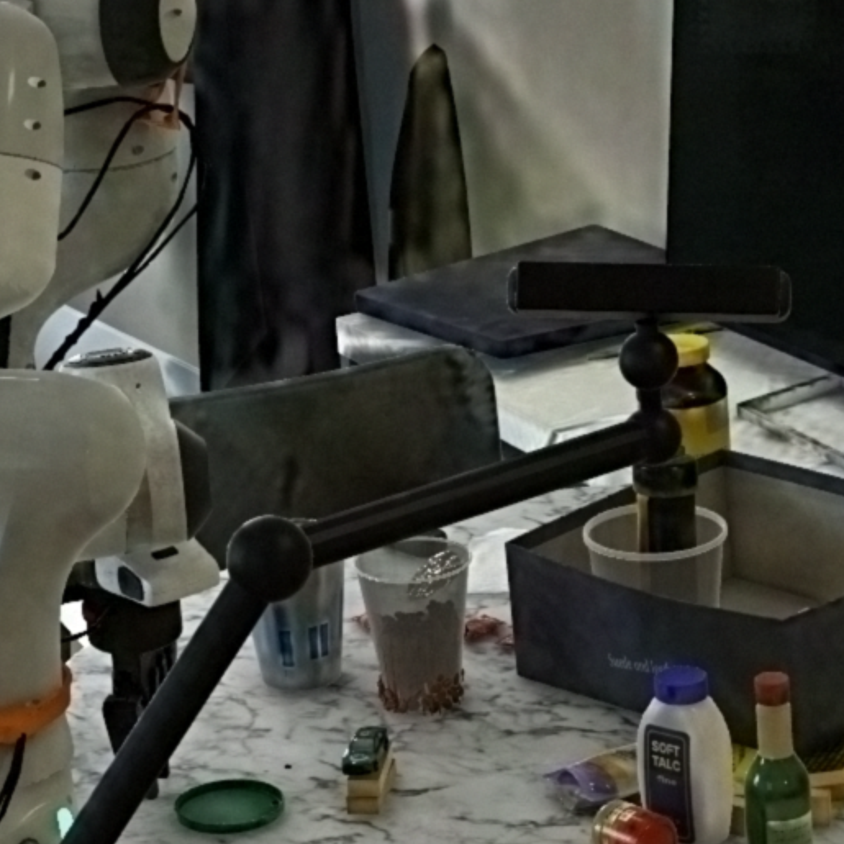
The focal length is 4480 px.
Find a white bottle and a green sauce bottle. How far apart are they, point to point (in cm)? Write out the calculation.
White bottle: pixel (672, 735), depth: about 333.0 cm
Green sauce bottle: pixel (766, 830), depth: about 323.2 cm
Gap in the image plane: about 9.1 cm
Depth gap = 333.0 - 323.2 = 9.8 cm
Total distance = sqrt(gap in the image plane^2 + depth gap^2) = sqrt(9.1^2 + 9.8^2) = 13.4 cm
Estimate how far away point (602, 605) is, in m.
3.581
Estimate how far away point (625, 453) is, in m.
2.765
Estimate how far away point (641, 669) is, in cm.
358.4
